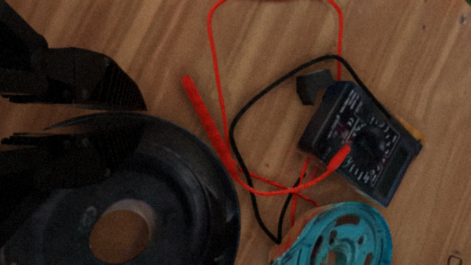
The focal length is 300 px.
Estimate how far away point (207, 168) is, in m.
0.216
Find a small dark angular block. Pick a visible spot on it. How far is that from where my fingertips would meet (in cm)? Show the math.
Where the fingertips would meet: pixel (125, 116), depth: about 18.1 cm
Small dark angular block: pixel (312, 87), depth: about 25.8 cm
Forward = object depth - fingertip depth = 25.8 - 18.1 = 7.7 cm
Right of the fingertips: about 13.1 cm
Down from the fingertips: about -2.9 cm
Distance = sqrt(forward^2 + right^2 + down^2) = sqrt(7.7^2 + 13.1^2 + (-2.9)^2) = 15.5 cm
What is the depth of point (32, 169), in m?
0.102
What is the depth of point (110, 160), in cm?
14.6
